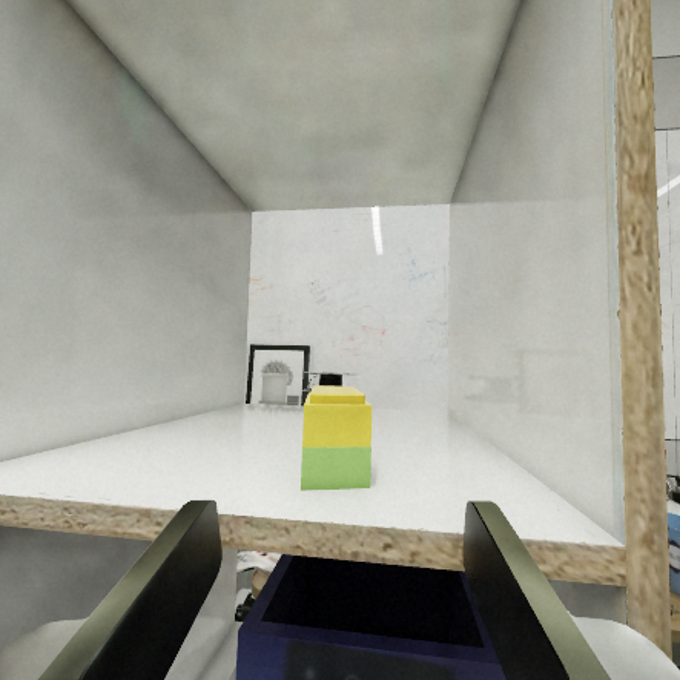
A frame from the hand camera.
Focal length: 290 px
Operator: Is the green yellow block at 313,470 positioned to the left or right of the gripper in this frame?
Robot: left
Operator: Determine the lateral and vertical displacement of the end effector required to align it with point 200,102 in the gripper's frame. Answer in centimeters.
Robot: 13.5 cm to the left, 22.8 cm up
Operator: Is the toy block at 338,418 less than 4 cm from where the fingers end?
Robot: no
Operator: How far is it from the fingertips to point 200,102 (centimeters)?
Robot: approx. 34.4 cm
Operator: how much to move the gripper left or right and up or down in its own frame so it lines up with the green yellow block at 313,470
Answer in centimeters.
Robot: 1.6 cm to the left, 1.6 cm down
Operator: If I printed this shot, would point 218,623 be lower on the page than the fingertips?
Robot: yes
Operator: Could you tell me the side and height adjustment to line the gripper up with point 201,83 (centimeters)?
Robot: 12.5 cm to the left, 23.2 cm up
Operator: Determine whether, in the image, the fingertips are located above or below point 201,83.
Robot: below
